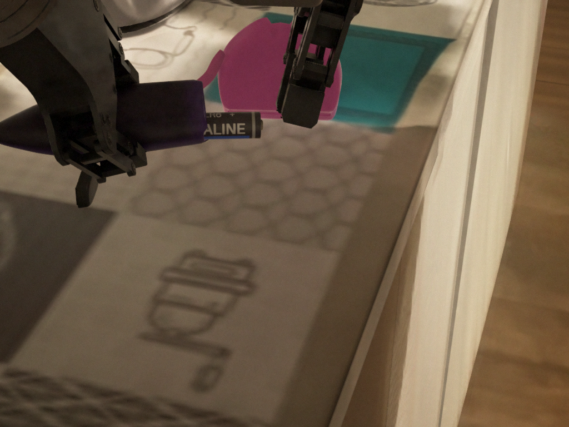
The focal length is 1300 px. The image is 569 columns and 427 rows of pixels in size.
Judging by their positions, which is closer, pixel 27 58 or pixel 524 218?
pixel 27 58

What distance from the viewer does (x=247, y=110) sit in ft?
2.564

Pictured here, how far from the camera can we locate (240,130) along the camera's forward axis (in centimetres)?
64.7

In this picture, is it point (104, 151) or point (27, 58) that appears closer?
point (27, 58)

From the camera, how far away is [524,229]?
214.6 centimetres

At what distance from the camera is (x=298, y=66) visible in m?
0.614

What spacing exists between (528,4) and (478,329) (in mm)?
445

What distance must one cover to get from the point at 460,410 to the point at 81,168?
3.595 ft

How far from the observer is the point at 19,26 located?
0.501 metres

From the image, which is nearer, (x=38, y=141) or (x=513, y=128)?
(x=38, y=141)

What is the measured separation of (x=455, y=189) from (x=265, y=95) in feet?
1.015

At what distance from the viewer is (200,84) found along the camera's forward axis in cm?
64.9

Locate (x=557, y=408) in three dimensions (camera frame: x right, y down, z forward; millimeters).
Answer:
(376, 268, 1790)

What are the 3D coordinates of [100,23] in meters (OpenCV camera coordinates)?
(-0.085, -0.088, 0.602)

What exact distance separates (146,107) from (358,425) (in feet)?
0.691

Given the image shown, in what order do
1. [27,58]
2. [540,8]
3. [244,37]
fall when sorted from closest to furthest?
[27,58] < [244,37] < [540,8]

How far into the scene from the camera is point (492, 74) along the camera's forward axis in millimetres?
1122

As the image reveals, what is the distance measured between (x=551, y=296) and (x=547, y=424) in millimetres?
289

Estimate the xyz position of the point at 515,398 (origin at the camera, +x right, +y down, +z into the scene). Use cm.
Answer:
(32.1, 25.7, 180.6)

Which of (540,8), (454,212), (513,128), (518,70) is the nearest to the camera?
(454,212)

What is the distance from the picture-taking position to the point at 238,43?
741 millimetres

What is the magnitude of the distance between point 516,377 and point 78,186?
124.5cm

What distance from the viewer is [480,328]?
1.722 metres
